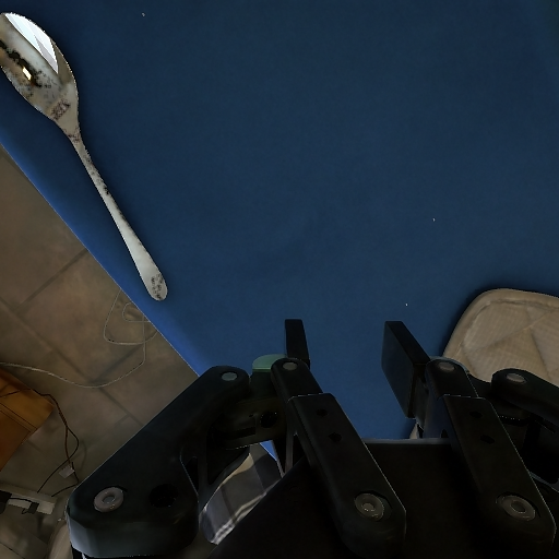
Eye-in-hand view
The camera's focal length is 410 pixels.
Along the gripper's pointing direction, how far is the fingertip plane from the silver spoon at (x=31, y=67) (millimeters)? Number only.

99

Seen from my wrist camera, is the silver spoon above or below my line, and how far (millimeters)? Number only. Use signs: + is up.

121

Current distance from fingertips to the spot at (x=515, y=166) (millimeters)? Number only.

214

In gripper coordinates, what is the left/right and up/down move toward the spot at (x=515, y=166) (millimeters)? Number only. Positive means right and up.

(144, 66)

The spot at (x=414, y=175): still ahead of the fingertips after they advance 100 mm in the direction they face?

yes

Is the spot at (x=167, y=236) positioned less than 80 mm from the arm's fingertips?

no

